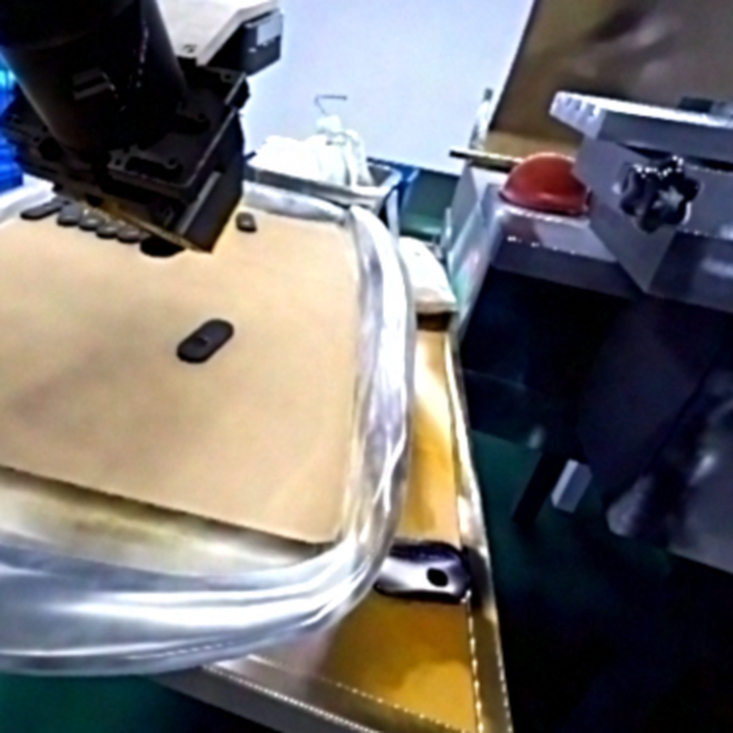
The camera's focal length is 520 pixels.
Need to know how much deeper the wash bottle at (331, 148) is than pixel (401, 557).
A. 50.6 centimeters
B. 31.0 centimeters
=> B. 31.0 centimeters
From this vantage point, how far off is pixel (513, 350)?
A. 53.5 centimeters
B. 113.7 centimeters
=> A. 53.5 centimeters
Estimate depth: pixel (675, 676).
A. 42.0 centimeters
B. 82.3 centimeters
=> B. 82.3 centimeters
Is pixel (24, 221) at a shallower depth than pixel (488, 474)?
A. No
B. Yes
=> B. Yes
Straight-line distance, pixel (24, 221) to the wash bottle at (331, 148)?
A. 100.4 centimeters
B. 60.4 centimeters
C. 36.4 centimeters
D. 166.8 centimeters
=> C. 36.4 centimeters
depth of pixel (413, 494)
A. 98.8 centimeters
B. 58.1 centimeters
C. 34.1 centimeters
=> C. 34.1 centimeters
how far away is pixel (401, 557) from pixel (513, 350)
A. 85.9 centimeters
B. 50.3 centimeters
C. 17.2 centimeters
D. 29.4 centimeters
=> D. 29.4 centimeters
